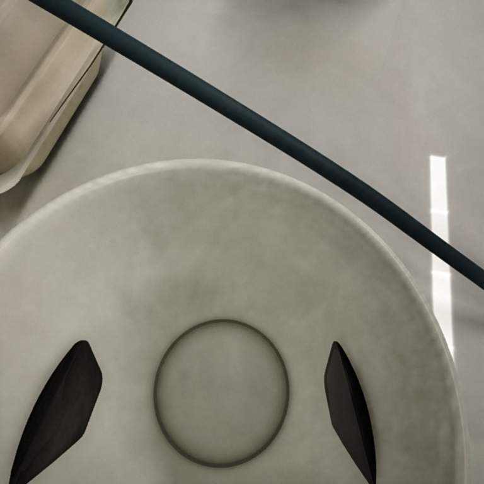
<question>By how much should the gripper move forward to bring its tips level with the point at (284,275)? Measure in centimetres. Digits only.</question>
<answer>0.7</answer>
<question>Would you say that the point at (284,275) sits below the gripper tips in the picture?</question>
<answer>No.</answer>
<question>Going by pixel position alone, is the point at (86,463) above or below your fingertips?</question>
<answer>Below.</answer>
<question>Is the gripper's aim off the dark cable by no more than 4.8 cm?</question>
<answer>No.</answer>
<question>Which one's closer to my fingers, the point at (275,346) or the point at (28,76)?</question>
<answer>point at (275,346)</answer>
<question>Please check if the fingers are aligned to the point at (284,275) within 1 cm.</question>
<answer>No.</answer>
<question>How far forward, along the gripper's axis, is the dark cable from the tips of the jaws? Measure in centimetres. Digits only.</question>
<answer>6.5</answer>
